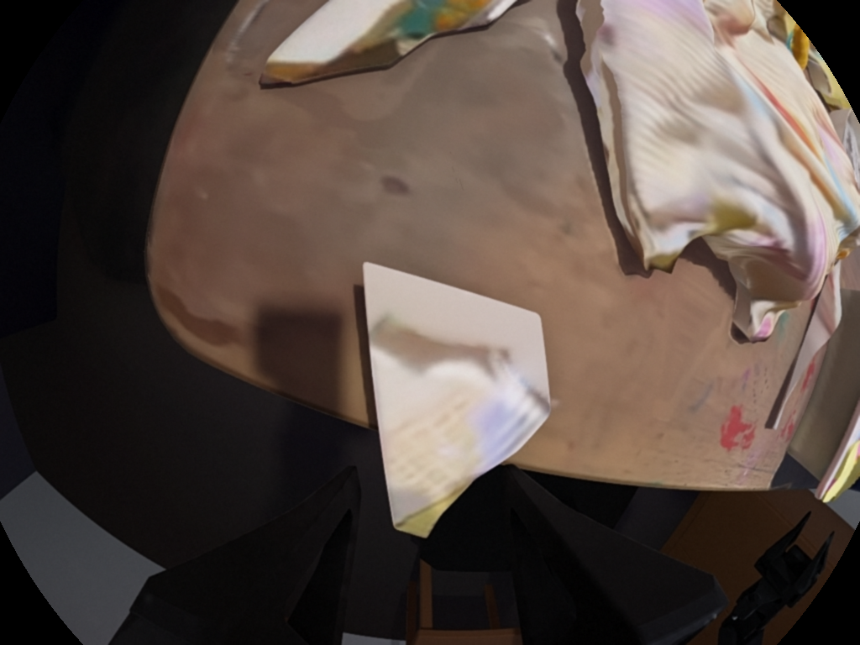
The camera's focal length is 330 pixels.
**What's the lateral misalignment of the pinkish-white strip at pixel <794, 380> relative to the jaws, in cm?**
right by 25.0 centimetres

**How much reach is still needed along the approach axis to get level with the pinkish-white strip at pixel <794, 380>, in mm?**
24 millimetres

